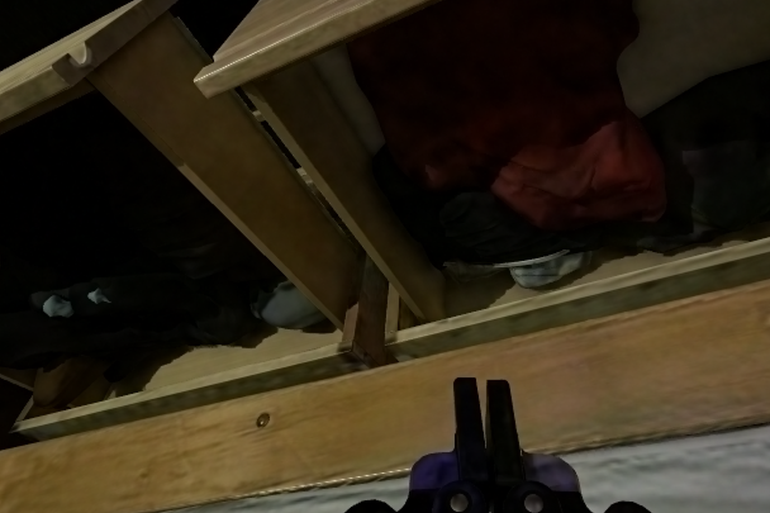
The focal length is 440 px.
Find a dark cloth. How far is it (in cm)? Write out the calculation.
Position in the image: (728, 162)
Edge pixels: (702, 79), (745, 227)
Size in pixels = √((745 - 702)² + (227 - 79)²) = 154 px
Actual size ≈ 18.5 cm
Depth = focal length × actual size / size in pixels = 440 × 18.5 / 154 = 52.9 cm
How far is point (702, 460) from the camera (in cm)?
32.1
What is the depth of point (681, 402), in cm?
33.9
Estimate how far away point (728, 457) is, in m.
0.316
